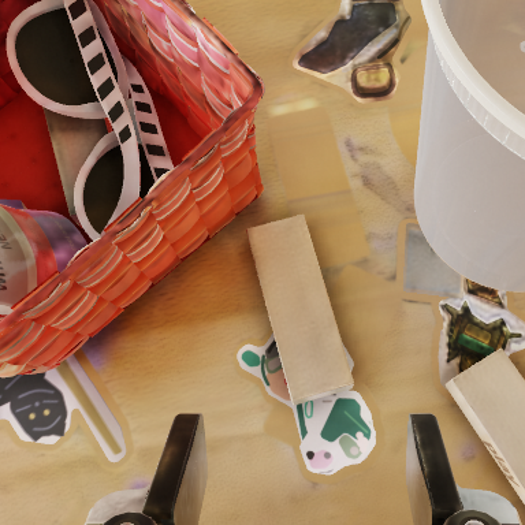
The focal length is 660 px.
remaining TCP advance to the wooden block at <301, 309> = 9.1 cm
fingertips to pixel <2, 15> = 22.6 cm
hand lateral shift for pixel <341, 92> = right: 1.5 cm
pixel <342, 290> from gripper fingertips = 11.1 cm
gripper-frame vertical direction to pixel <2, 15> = up
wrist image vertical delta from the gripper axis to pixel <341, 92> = up: 6.8 cm
